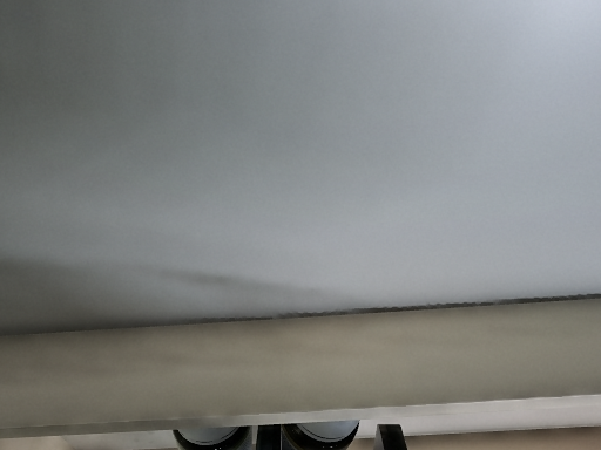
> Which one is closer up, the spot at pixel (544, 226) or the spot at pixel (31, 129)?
The spot at pixel (31, 129)
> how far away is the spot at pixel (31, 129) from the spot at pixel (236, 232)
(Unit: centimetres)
4.4 cm
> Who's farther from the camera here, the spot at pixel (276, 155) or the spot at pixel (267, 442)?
The spot at pixel (267, 442)
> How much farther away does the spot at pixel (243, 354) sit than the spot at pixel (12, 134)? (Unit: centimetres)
2.7 cm
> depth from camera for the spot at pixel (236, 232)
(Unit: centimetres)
8.2 cm
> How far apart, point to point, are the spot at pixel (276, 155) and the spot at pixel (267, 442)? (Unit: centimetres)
8.3 cm
